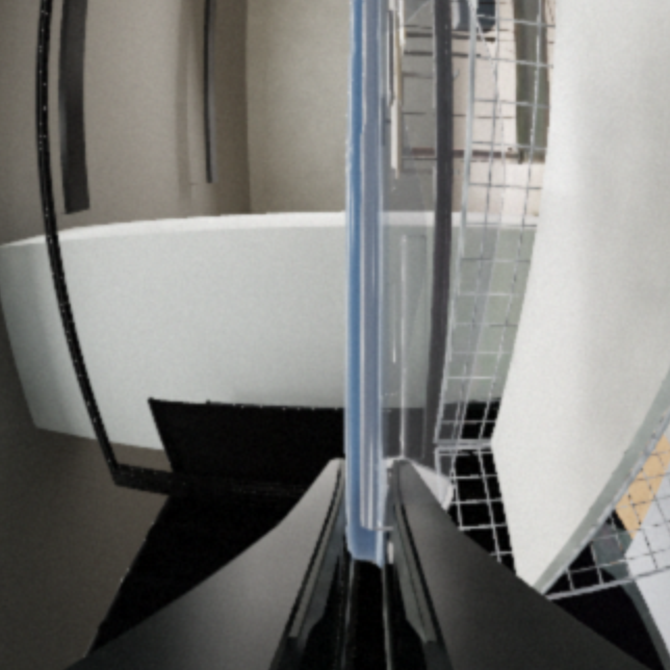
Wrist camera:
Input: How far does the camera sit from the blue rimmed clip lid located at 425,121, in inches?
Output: Around 2.7 in.
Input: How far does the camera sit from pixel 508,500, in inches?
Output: Around 11.3 in.
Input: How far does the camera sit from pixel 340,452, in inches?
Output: Around 52.4 in.
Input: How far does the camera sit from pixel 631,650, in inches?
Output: Around 27.7 in.
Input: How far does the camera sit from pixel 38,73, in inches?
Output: Around 33.6 in.
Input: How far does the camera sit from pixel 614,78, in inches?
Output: Around 4.9 in.
